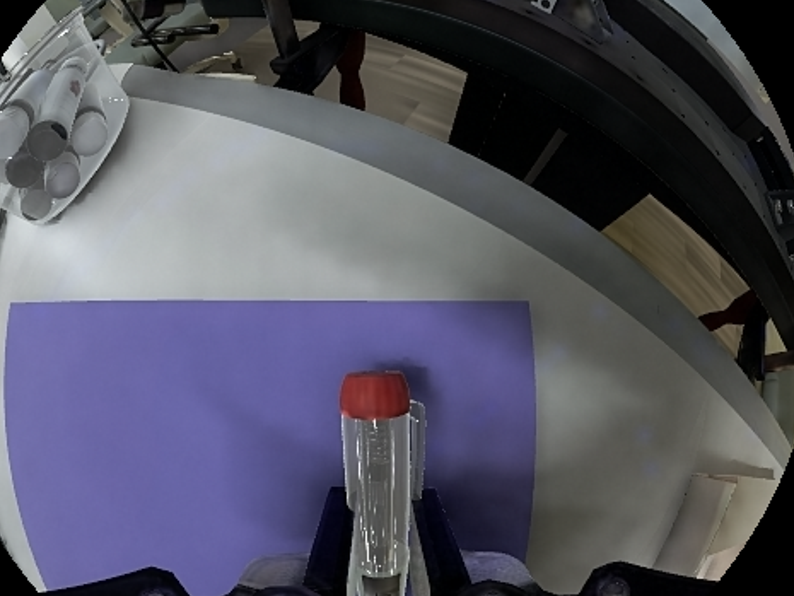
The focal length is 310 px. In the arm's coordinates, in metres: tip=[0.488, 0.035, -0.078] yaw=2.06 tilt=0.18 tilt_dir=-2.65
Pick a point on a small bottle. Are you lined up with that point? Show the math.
Small bottle: pixel (58, 192)
Spot straight below the gripper: (381, 509)
Gap right in the image ≈ -0.159 m
Gap up in the image ≈ 0.112 m
Image right, in the arm's axes = (cos(yaw), sin(yaw)) = (cos(2.06), sin(2.06)) = (-0.470, 0.883)
Image up, in the arm's axes = (-sin(yaw), cos(yaw)) = (-0.883, -0.470)
Move = gap right × image right + gap up × image up = -0.159 × (-0.470, 0.883) + 0.112 × (-0.883, -0.470) = (-0.024, -0.193) m
Goal = tip + move = (0.488, 0.035) + (-0.024, -0.193) = (0.464, -0.158) m
Distance to move = √((-0.024)² + (-0.193)²) = 0.194 m
Lined up (within 0.02 m)? 0.194 ≥ 0.02, so no
